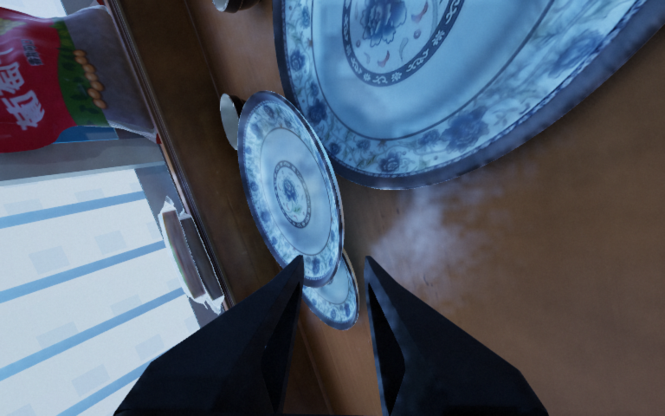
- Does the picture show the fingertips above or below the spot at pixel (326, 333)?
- The fingertips appear above the spot at pixel (326, 333) in the picture.
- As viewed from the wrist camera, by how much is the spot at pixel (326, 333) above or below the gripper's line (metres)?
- Move 0.217m down.
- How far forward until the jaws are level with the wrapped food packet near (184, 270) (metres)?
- Approx. 0.107m.
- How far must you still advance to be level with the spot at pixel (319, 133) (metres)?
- 0.070m forward.
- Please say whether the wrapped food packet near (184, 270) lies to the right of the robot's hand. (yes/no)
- no
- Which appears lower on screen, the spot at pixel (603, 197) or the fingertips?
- In the photo, the fingertips appear lower than the spot at pixel (603, 197).
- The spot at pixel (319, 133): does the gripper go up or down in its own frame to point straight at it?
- In the gripper's frame, pointing straight at the spot at pixel (319, 133) requires the gripper to move up.
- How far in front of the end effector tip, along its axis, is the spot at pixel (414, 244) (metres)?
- 0.021m.
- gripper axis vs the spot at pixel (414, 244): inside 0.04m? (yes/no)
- no
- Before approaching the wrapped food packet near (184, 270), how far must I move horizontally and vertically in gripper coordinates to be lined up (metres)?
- It's 0.202m left and 0.115m down in the gripper's frame.
